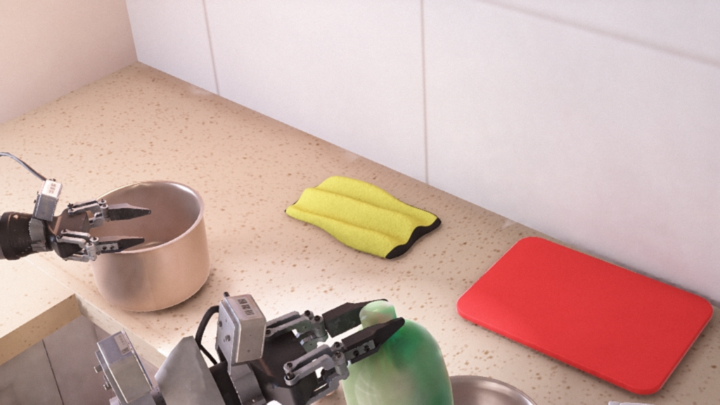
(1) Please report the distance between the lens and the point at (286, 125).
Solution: approx. 2.11 metres
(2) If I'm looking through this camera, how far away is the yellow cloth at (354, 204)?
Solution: approx. 1.79 metres
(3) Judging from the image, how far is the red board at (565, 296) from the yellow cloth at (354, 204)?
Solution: approx. 0.42 metres
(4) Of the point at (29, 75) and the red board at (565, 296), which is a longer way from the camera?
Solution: the point at (29, 75)
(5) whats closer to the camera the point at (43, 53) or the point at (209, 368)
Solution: the point at (209, 368)
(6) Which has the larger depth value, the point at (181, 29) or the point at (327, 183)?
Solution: the point at (181, 29)
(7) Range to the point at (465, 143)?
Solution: approx. 1.77 metres
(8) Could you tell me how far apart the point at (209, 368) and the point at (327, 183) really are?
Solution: approx. 1.06 metres
